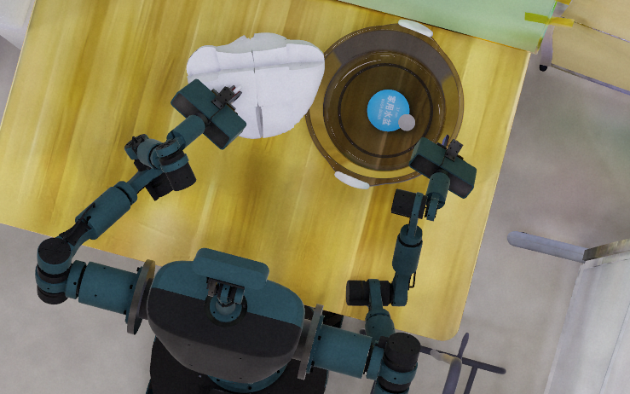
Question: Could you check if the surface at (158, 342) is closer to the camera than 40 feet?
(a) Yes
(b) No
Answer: a

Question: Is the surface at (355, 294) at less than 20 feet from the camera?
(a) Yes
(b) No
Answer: a

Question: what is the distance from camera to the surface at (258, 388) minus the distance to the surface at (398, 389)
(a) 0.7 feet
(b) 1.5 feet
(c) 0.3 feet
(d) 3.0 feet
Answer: d

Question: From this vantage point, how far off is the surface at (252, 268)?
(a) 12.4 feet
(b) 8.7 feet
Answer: a

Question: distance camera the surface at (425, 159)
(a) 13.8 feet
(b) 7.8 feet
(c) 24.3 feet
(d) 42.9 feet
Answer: a

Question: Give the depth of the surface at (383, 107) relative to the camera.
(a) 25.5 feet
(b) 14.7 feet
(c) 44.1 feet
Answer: b

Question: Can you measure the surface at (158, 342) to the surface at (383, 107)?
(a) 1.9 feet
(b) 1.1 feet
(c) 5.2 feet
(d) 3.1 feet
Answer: d

